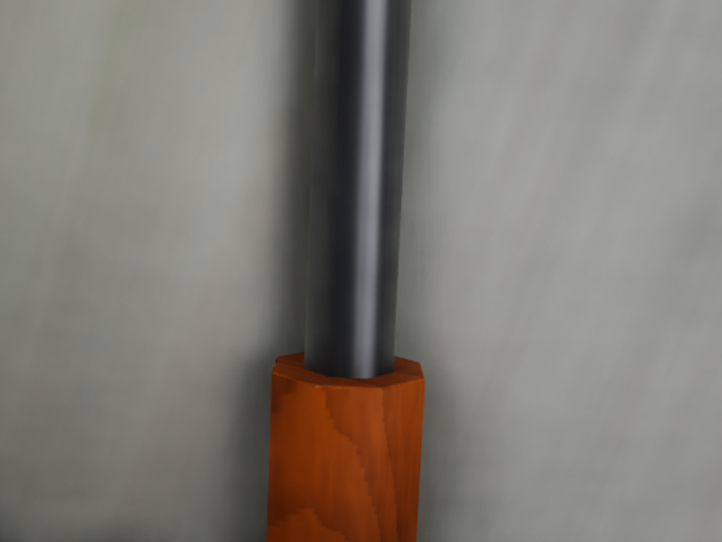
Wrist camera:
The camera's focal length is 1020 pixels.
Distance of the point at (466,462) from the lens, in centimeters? 12.8 cm.
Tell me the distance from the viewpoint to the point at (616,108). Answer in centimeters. 12.0 cm.
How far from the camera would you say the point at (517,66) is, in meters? 0.119 m.
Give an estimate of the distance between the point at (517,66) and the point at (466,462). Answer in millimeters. 49 mm.
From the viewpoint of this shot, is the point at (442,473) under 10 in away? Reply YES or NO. YES.
